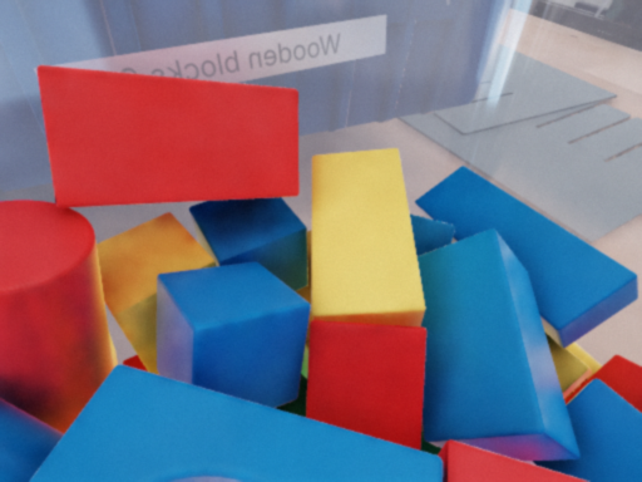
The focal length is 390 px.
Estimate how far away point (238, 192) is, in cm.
9.6
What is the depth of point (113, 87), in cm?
8.0
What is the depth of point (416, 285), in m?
0.095
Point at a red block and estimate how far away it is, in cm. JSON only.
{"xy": [241, 148], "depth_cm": 9.4}
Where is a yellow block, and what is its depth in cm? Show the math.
Position in the image: (374, 273)
Edges: (312, 237), (413, 237)
Size in the image = 413 - 312 = 101 px
Actual size ≈ 2.7 cm
Depth = focal length * actual size / size in the image = 390 * 2.7 / 101 = 10.4 cm
